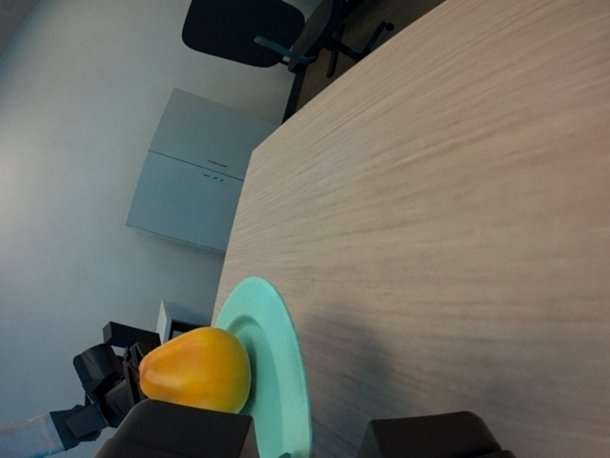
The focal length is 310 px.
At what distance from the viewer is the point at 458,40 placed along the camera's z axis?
0.855ft

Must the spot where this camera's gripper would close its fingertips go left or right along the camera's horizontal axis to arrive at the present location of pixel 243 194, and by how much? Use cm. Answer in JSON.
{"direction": "left", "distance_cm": 16.9}

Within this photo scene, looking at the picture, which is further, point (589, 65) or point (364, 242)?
point (364, 242)

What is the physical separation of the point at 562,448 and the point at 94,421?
18.88 inches

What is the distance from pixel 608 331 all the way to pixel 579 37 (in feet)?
0.677

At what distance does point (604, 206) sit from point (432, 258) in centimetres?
14.2

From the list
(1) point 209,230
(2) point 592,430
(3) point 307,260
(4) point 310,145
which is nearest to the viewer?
(2) point 592,430

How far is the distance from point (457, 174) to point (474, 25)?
0.170m

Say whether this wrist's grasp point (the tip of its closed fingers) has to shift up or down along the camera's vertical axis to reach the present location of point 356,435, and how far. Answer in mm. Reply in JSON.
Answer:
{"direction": "down", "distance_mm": 84}

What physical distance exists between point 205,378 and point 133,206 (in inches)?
74.24

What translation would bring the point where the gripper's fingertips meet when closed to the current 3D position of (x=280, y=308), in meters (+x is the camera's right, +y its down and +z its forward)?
(-0.011, -0.064, 0.057)

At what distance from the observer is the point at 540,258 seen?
0.158m

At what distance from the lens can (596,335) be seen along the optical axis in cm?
11.2

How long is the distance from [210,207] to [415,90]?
1.841 metres

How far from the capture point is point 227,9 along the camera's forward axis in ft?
3.785

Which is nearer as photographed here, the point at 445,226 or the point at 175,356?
the point at 175,356

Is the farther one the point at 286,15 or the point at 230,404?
the point at 286,15

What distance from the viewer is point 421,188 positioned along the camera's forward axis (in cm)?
27.3

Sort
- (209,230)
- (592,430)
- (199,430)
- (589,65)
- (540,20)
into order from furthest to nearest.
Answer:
1. (209,230)
2. (540,20)
3. (589,65)
4. (592,430)
5. (199,430)

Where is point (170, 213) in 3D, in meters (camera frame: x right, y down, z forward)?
(-0.856, -0.098, 1.867)

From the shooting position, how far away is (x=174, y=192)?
1.886 m

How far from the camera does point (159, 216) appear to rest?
1831mm

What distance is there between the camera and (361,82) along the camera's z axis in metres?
0.425

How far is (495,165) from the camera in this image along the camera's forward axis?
0.205 metres

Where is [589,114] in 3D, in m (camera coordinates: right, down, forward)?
(0.188, -0.076, 0.136)

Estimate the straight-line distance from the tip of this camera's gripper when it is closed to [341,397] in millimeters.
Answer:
178

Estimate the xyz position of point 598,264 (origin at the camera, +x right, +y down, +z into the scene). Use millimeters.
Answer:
(166, 20, 121)
